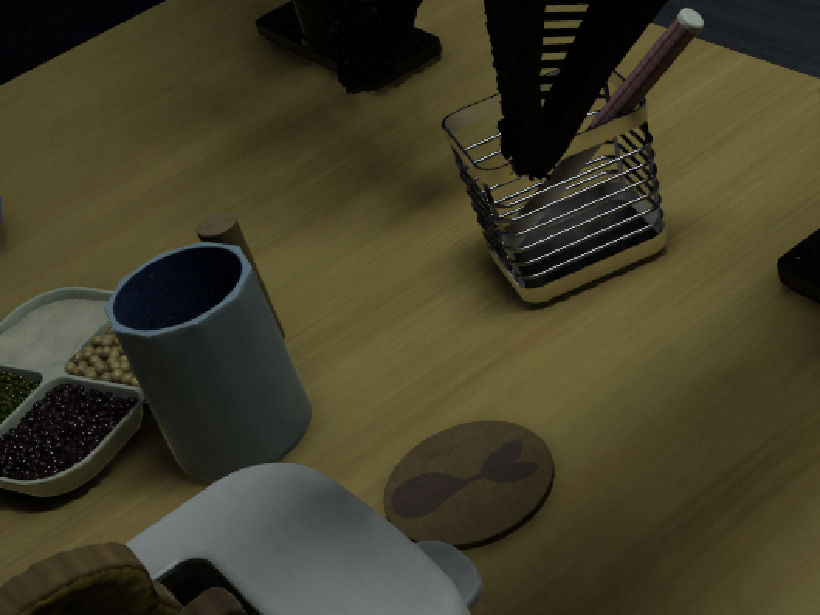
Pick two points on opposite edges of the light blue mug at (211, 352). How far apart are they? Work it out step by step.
True size ≈ 8.2 cm
Opposite edges: (139, 384), (280, 323)
Apparent size = sqrt((280 - 139)^2 + (384 - 323)^2) = 154 px
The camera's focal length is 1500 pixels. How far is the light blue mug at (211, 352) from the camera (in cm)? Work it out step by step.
Distance from the camera = focal length * true size / apparent size = 1500 * 8.2 / 154 = 79.9 cm
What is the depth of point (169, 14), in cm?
139.8
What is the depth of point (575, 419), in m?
0.801
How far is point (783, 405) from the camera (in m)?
0.770
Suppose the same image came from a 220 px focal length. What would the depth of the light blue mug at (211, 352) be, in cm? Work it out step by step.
Distance from the camera = focal length * true size / apparent size = 220 * 8.2 / 154 = 11.7 cm
